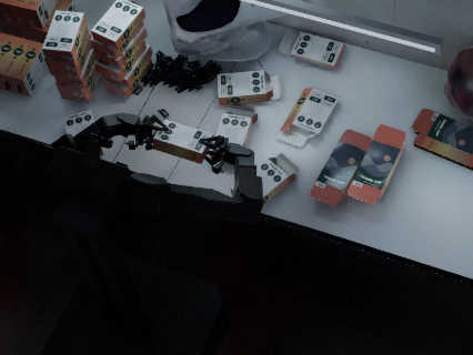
Ignore everything else; how wide is the travel cup sleeve at pixel (389,139) (metres)? About 0.12 m, judging by the image.
How far are the flat travel cup carton at pixel (462,139) and the travel cup box at pixel (122,23) from each other (metres)? Roughly 1.38 m.
